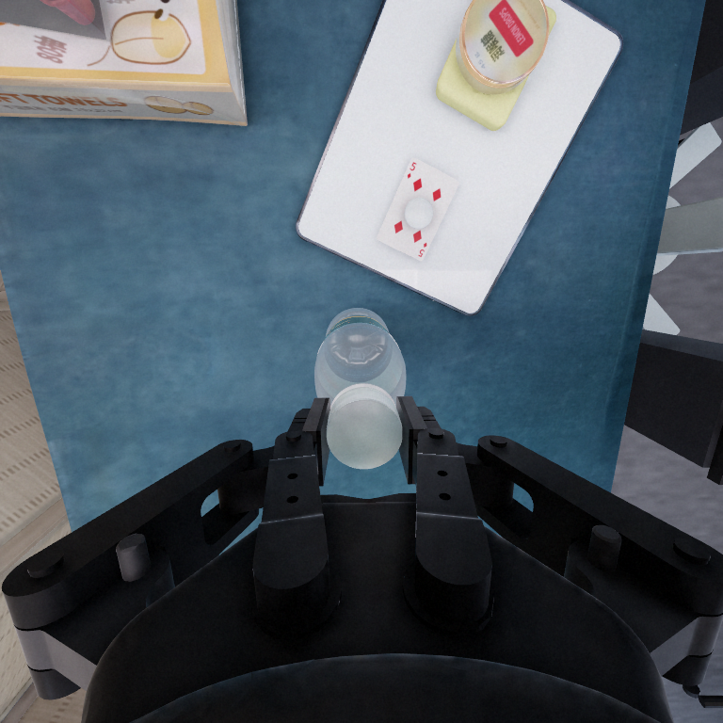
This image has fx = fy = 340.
Compute the depth of the spot at <117, 41> in camera coordinates. Use cm. Return JSON.

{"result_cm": 25.6}

How long would a straight line from the yellow sponge located at <484, 105> to the white puck located at <418, 218> be, in cm? Return JSON.

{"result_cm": 11.2}

What's the range from the camera to the yellow sponge located at <484, 105>, in cm? Return JSON.

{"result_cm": 31.3}

